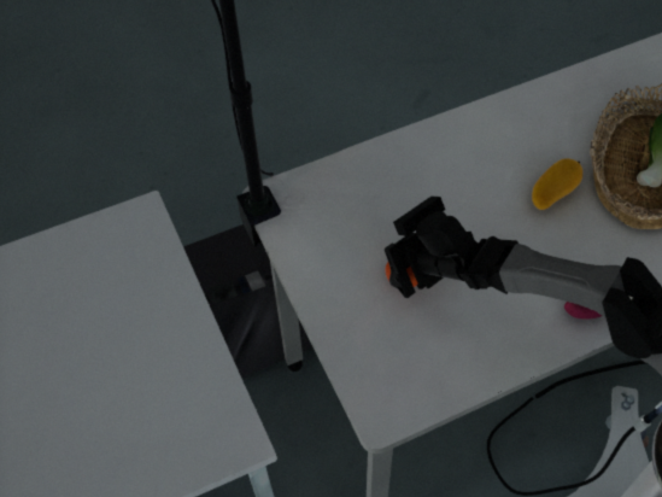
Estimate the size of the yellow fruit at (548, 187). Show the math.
True span ≈ 11.9 cm
Endpoints: (531, 201), (579, 165)
Span in the image = √((579 − 531)² + (201 − 165)²) = 60 px
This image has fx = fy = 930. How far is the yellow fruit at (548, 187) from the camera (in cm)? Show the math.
Depth = focal length × true span / span in the image = 930 × 11.9 / 60 = 184.4 cm
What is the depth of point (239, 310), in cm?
213.0
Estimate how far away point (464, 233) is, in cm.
149.3
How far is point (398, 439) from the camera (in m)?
1.581
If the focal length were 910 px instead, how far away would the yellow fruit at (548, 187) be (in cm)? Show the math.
Depth = focal length × true span / span in the image = 910 × 11.9 / 60 = 180.5 cm
